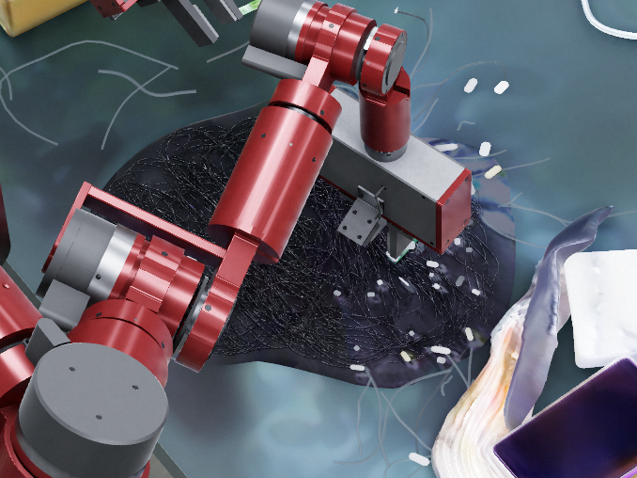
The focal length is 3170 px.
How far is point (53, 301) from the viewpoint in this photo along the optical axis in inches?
96.58

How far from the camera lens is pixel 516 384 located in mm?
2766

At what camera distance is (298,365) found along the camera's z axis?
2.822m

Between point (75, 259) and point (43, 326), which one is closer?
point (43, 326)

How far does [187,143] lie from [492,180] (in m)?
0.285

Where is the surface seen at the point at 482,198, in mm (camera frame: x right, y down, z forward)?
(151, -38, 2921)

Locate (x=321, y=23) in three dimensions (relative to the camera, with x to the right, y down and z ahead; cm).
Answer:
(0.3, -17.6, 258.0)

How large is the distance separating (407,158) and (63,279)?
0.367 m

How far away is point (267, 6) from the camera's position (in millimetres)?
2588

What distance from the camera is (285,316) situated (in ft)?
9.314

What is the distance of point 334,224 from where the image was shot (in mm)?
2893

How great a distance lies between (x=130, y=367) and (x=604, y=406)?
0.670 meters

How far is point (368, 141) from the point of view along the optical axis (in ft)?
8.758

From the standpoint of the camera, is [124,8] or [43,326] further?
[124,8]

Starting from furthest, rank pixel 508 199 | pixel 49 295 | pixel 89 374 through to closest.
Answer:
pixel 508 199 > pixel 49 295 > pixel 89 374

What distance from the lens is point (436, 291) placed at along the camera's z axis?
2.859 m

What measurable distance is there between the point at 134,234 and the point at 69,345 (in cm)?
30.1
